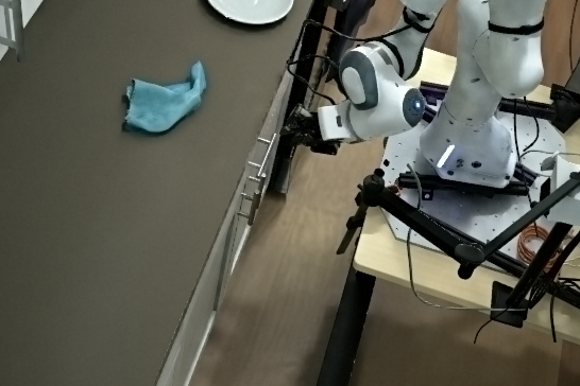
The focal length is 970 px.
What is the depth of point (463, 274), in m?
1.44
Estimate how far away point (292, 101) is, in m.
2.65
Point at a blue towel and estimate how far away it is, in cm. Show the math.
Location: (149, 108)
Edge pixels: (126, 110), (202, 90)
Apparent size = √((202 − 126)² + (110 − 90)²) = 79 px
Actual size ≈ 15.5 cm
Depth = focal length × actual size ÷ apparent size = 970 × 15.5 ÷ 79 = 190.3 cm
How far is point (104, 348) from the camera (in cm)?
162.8
